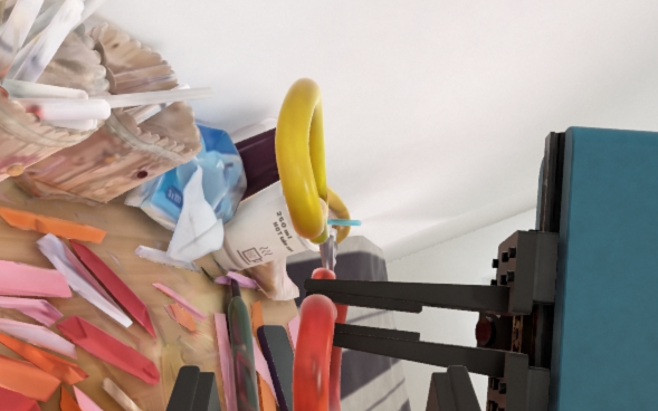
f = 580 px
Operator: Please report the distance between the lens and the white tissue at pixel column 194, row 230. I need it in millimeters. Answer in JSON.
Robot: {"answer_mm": 541}
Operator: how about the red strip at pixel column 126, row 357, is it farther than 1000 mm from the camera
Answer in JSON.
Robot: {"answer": false}
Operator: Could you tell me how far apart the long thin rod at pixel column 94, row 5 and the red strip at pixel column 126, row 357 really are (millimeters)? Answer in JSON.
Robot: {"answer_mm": 236}
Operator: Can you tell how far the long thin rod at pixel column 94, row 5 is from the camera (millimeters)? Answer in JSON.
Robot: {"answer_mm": 331}
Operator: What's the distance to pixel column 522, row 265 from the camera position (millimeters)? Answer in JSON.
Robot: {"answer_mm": 189}
